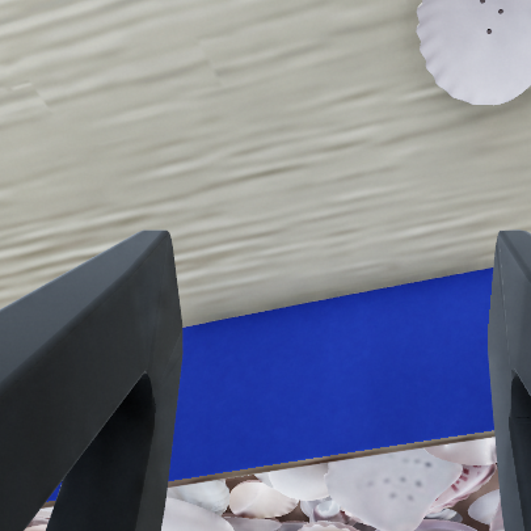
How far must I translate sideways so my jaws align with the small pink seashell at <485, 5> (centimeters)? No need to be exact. right 2cm
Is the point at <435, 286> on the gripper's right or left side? right
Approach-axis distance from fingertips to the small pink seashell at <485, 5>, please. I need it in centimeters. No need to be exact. around 8cm
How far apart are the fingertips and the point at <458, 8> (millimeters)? around 78mm
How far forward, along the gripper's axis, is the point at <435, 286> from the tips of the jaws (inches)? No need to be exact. around 4in
